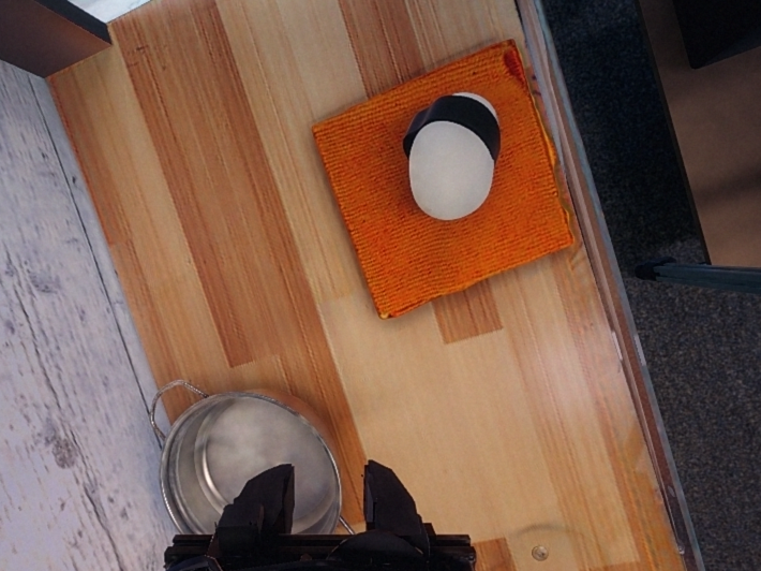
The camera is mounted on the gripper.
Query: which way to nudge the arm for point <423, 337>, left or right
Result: Right
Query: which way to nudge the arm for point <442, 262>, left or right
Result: Right
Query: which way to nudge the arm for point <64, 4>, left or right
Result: Left
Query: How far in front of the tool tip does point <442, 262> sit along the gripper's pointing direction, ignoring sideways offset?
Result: 1.7 inches
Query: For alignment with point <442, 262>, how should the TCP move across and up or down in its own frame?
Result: 2.1 inches to the right, then 3.6 inches up
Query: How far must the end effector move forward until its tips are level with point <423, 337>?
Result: 2.1 inches
